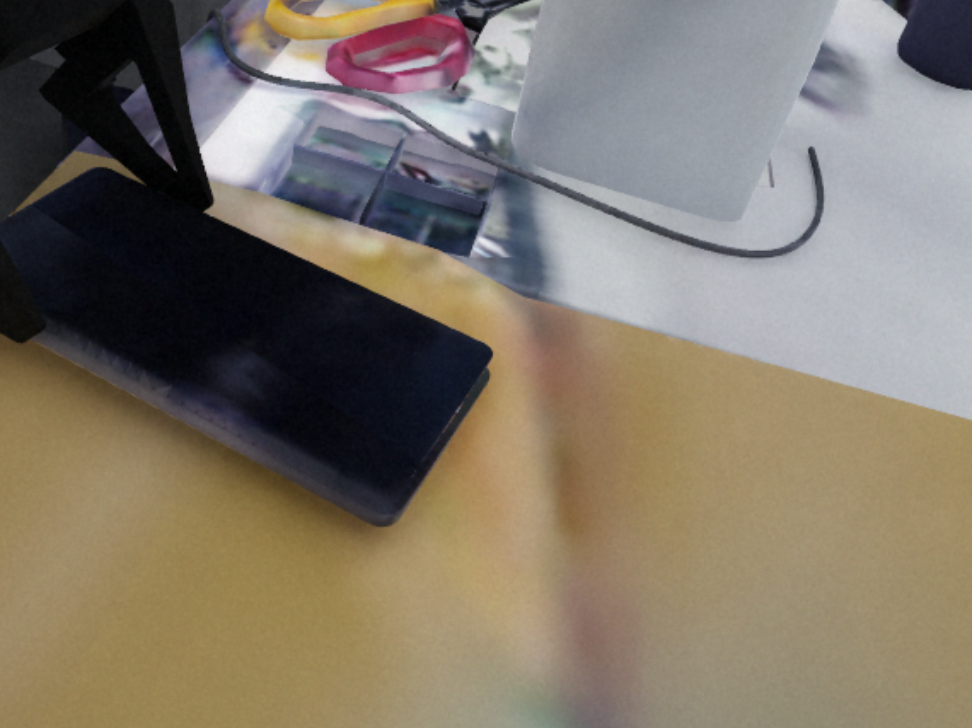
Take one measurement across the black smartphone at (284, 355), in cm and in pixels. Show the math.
True span ≈ 17.1 cm
Edges: (18, 211), (448, 445)
Span in the image = √((448 − 18)² + (445 − 211)²) = 490 px
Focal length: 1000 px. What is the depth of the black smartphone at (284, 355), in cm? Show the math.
Distance = focal length × true span ÷ span in the image = 1000 × 17.1 ÷ 490 = 34.9 cm
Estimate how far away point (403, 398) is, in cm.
32.4
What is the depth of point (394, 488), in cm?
29.2
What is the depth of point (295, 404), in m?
0.309
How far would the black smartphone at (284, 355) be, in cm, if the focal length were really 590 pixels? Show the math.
Distance = focal length × true span ÷ span in the image = 590 × 17.1 ÷ 490 = 20.6 cm
